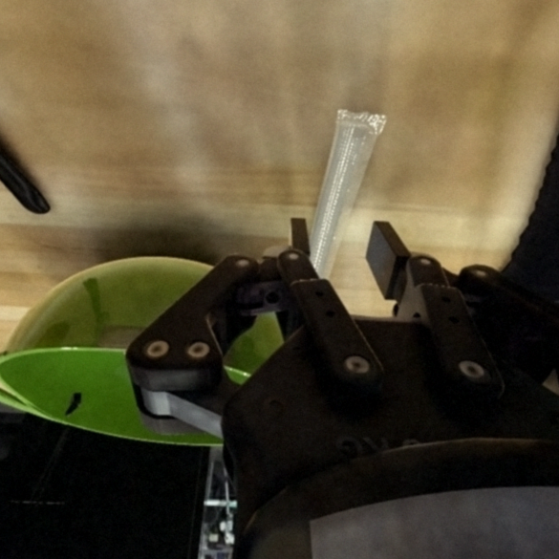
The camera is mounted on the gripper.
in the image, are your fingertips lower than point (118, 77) Yes.
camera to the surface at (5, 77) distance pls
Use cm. 14.2 cm.
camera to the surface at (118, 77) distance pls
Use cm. 14.0 cm.
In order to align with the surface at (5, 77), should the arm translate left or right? Left.
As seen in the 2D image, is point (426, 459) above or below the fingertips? Below.
